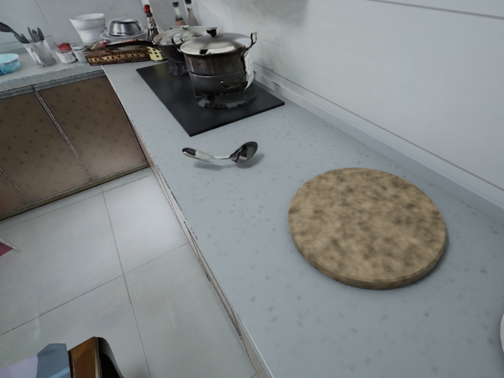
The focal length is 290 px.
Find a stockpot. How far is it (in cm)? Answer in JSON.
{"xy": [210, 61], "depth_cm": 97.1}
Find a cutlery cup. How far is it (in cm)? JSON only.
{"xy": [41, 50], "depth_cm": 159.5}
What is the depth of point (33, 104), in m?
1.630
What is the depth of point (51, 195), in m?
1.933
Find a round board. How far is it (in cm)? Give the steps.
Pixel: (375, 217)
Edges: (290, 202), (441, 253)
Size in pixels = sqrt((441 - 290)**2 + (253 - 202)**2) = 159 px
True size ~ 31.9 cm
Depth = focal length * true size / size in pixels = 290 * 31.9 / 159 = 58.2 cm
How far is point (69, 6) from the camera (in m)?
1.650
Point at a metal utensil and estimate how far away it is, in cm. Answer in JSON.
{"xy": [241, 154], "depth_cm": 80.6}
